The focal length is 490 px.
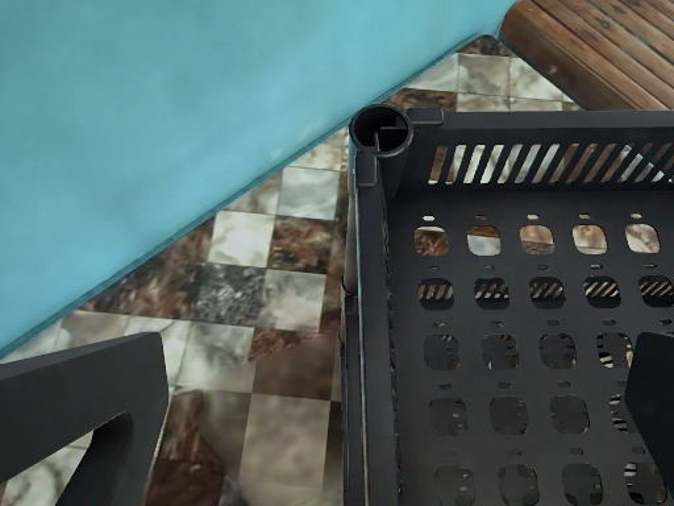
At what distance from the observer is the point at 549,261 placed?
17.9 centimetres

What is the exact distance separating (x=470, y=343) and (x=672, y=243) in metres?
0.087

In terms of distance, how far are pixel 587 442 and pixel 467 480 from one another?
0.506ft

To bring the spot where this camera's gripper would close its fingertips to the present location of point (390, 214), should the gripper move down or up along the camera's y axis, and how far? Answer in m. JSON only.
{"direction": "up", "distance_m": 0.034}

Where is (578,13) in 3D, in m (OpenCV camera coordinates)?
(0.331, -0.327, 0.673)

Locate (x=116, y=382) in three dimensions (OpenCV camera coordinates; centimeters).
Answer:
(-3.0, 1.8, 6.7)

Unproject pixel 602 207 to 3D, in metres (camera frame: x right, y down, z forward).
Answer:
(0.101, -0.017, 0.188)

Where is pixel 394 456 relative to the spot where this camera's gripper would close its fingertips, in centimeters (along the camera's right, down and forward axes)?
(0.4, 3.2, 3.8)

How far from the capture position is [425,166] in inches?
6.95

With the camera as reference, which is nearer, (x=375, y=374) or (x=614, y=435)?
(x=375, y=374)

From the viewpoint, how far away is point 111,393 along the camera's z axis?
6.5 cm

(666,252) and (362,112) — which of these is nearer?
(362,112)

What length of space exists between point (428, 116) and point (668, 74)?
0.646 meters

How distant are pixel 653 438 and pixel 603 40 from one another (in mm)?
723

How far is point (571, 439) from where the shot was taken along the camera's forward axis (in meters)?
0.157

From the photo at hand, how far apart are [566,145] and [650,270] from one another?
0.057 m

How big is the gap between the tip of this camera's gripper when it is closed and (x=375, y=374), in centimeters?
4.7

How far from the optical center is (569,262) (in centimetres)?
17.9

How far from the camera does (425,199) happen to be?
189mm

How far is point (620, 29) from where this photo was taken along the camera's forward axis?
2.174ft

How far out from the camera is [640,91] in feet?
2.048

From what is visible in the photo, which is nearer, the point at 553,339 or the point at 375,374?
the point at 375,374

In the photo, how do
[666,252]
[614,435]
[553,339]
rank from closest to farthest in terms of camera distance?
[614,435] → [666,252] → [553,339]

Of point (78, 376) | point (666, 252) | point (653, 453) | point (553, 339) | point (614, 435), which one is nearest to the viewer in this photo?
point (78, 376)

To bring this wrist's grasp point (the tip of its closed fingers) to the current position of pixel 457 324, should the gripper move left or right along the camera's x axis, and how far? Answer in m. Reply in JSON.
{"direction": "right", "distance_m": 0.031}

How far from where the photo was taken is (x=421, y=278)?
177 mm

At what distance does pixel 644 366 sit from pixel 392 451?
0.212ft
